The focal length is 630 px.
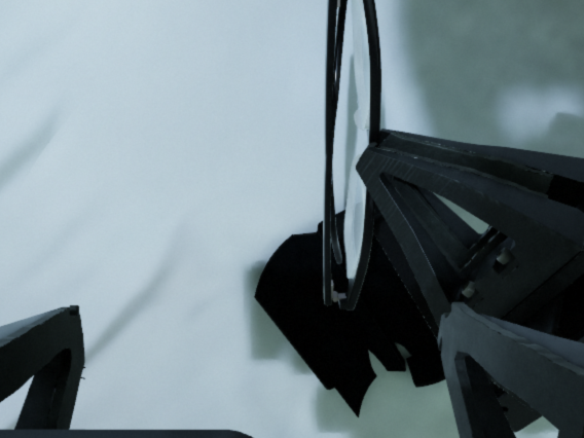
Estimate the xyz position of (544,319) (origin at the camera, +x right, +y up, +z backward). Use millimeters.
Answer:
(82, -33, -210)

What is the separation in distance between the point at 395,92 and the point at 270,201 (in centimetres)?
9.8

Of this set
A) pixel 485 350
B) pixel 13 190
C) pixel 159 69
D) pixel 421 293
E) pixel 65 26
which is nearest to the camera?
pixel 485 350

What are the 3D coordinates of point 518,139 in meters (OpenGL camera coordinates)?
(0.136, 0.048, -0.387)

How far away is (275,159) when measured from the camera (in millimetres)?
370

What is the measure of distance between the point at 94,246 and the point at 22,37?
13.3 cm

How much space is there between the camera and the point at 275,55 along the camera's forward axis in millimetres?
332

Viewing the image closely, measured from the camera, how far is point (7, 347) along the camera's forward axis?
0.363ft

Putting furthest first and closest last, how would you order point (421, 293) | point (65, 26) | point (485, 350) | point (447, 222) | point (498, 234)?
point (421, 293) → point (65, 26) → point (447, 222) → point (498, 234) → point (485, 350)

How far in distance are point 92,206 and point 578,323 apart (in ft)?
0.863

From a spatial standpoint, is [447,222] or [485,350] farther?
[447,222]

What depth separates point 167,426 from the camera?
1.619ft

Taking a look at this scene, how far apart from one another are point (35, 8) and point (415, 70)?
0.655 ft

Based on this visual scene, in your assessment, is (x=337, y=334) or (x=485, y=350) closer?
(x=485, y=350)

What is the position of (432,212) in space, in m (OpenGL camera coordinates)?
(0.057, 0.003, -0.261)

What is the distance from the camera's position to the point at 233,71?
334mm

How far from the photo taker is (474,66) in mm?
353

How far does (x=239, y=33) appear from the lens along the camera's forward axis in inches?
12.67

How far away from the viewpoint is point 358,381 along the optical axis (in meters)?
0.478

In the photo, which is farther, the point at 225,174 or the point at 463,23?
the point at 225,174

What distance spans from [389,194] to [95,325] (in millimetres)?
252

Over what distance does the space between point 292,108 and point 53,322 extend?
23.9 centimetres

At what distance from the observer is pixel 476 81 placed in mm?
359
